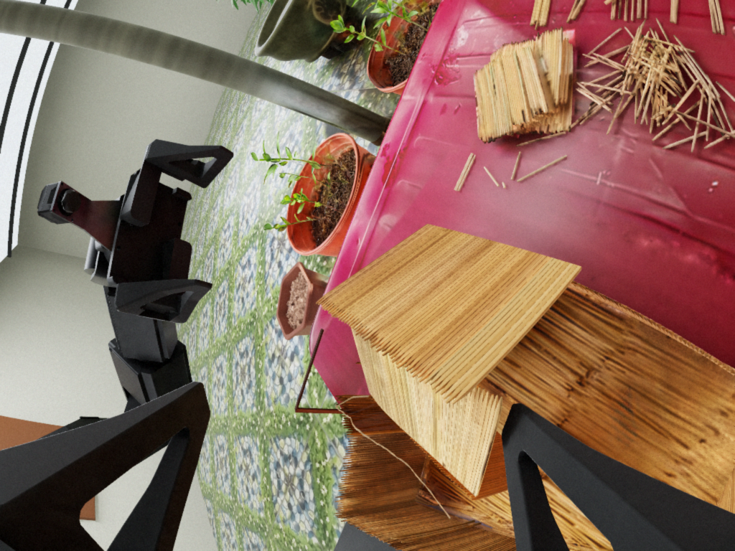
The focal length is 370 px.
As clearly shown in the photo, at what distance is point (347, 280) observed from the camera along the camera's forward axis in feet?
0.50

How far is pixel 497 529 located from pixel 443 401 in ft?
0.42

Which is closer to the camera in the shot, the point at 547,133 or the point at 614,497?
the point at 614,497

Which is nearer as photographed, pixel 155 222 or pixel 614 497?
pixel 614 497

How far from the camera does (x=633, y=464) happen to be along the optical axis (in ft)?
0.40

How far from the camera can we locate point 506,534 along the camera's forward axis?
0.536ft

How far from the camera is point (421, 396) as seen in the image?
0.12 m

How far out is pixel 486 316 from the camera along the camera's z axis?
0.353 ft

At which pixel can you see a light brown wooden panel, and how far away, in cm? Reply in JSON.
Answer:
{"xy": [436, 280], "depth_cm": 13.2}

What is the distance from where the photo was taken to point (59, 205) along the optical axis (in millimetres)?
206

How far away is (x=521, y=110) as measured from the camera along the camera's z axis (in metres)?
0.19

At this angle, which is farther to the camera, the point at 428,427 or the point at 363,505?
the point at 363,505

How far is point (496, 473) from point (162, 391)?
445 millimetres

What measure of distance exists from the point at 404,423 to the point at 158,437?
0.348ft

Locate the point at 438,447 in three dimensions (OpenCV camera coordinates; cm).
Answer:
(2.8, 6.7, 13.3)

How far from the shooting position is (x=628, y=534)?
4.2 centimetres

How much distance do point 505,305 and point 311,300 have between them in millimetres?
999

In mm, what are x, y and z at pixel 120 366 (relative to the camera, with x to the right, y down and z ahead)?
(-342, 126, 427)

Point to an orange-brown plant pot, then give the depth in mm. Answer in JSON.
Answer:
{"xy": [312, 209], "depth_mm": 1140}
